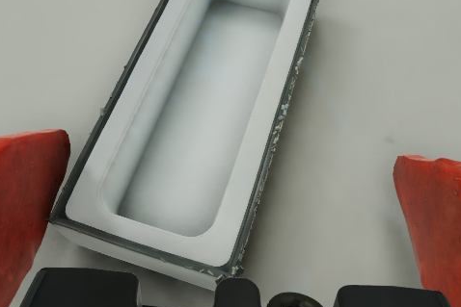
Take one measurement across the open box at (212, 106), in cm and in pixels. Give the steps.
Actual span ~ 4.7 cm
Endpoints: (120, 76), (280, 129)
Span in the image = sqrt((280 - 120)**2 + (129 - 76)**2) = 169 px
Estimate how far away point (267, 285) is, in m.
0.12
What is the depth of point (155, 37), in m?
0.12
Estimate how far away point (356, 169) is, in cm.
13.1
